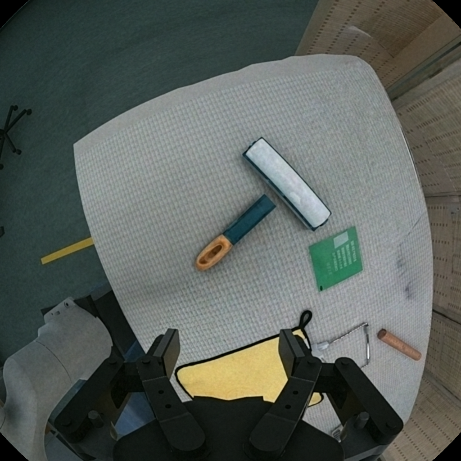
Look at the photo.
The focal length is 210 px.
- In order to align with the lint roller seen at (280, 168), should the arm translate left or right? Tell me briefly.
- right
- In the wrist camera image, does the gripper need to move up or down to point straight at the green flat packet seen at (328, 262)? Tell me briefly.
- The gripper should go up.
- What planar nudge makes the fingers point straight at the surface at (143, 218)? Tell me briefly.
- About 15.0 cm to the left and 8.7 cm up.
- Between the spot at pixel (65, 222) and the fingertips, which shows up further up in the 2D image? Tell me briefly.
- In the 2D image, the spot at pixel (65, 222) appears further up.
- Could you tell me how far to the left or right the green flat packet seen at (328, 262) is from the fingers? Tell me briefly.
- Probably 17.2 cm to the right.
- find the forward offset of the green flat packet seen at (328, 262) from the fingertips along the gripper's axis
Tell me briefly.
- Around 20.2 cm to go.
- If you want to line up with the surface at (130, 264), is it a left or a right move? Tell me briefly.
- Hmm, left.
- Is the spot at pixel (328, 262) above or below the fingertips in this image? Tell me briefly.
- In the image, the spot at pixel (328, 262) is above the fingertips.
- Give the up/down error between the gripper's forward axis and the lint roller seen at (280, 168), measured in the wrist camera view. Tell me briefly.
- Go 15.7 cm up.
